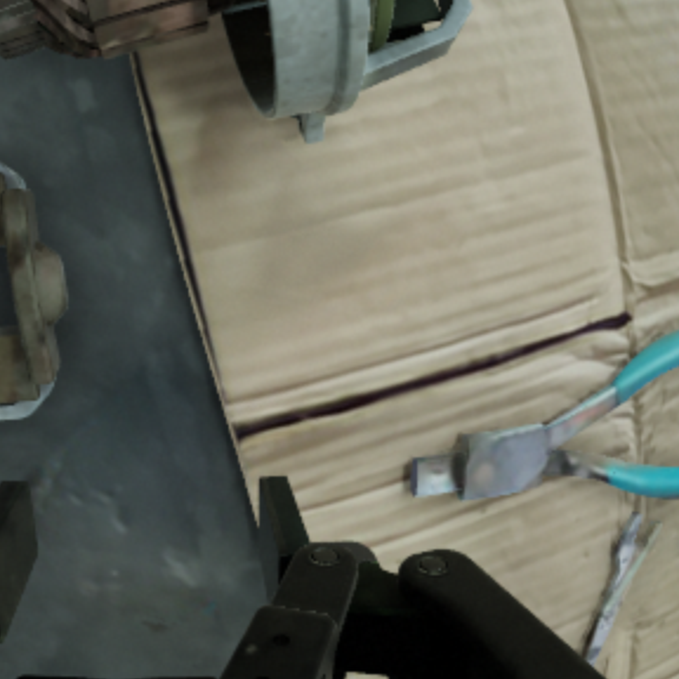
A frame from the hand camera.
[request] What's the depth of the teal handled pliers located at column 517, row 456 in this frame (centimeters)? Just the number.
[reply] 27.1
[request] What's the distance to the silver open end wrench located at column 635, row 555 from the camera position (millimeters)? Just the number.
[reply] 306
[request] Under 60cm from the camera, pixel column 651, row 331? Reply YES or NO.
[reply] YES
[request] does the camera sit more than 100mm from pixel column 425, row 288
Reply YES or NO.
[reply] YES
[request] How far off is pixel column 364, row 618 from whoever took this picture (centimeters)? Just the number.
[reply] 10.8
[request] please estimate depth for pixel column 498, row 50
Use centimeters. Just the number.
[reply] 24.8
